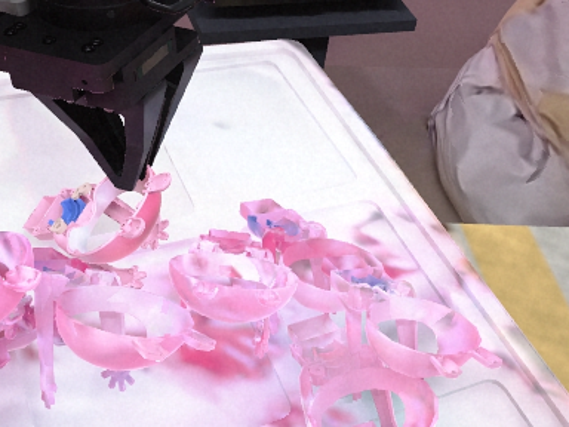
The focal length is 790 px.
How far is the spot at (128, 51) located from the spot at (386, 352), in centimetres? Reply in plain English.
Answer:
The spot at (128, 51) and the spot at (386, 352) are 17.1 centimeters apart.
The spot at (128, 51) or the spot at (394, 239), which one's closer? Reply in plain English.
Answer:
Of the spot at (394, 239) and the spot at (128, 51), the lower depth value goes to the spot at (128, 51).
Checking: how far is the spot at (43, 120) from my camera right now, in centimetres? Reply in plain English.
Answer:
The distance between the lens and the spot at (43, 120) is 53.6 centimeters.
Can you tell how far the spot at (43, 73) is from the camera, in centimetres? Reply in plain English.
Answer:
Relative to the camera, the spot at (43, 73) sits at a depth of 32.9 centimeters.
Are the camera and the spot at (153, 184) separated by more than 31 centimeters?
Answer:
Yep
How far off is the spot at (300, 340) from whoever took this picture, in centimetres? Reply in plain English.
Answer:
The spot at (300, 340) lies at roughly 40.0 centimeters from the camera.
